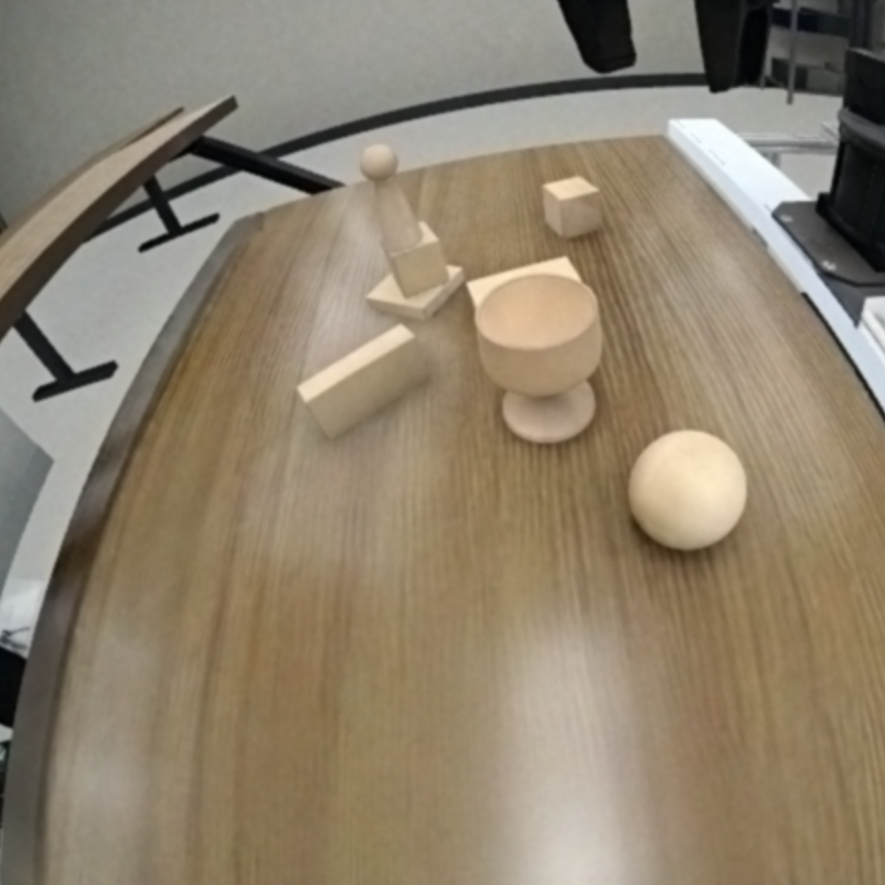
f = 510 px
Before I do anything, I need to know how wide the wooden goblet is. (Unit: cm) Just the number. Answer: 4
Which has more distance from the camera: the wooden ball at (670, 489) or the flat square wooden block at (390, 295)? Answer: flat square wooden block
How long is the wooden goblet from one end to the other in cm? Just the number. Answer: 7
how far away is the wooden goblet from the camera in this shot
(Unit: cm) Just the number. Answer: 21
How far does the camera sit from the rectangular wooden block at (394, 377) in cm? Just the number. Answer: 24
